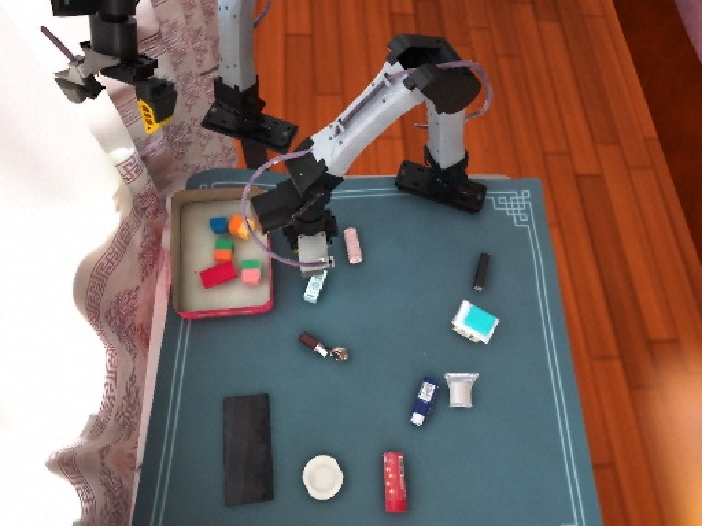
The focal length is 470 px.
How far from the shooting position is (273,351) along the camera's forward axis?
89.1cm

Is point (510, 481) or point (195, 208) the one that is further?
point (195, 208)

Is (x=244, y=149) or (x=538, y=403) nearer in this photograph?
(x=538, y=403)

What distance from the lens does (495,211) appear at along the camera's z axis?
104.7 centimetres

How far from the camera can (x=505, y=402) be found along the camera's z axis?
0.882 metres

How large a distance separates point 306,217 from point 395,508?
1.672 feet

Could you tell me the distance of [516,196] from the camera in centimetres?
106.2

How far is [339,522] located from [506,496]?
0.969 ft

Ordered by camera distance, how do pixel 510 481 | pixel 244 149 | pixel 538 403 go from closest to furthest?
pixel 510 481 → pixel 538 403 → pixel 244 149

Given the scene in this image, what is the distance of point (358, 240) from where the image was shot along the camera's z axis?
99.8 centimetres

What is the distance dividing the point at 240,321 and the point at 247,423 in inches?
7.60

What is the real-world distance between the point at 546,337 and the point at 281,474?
572mm

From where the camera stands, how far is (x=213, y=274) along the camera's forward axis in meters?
0.908

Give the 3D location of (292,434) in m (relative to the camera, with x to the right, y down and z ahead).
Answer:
(-0.104, 0.308, 0.834)

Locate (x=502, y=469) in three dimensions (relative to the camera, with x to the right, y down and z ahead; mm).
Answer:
(271, 369, 834)

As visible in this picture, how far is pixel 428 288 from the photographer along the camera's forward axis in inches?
37.96

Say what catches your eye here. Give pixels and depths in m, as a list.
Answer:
- black elongated box [484, 258]: 0.980 m
- red cylindrical container [394, 486]: 0.782 m
- white bandage roll [460, 392]: 0.848 m
- white carton [316, 288]: 0.922 m
- red long block [226, 273]: 0.910 m
- white packet [462, 312]: 0.882 m

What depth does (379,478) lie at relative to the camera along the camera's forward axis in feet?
2.672
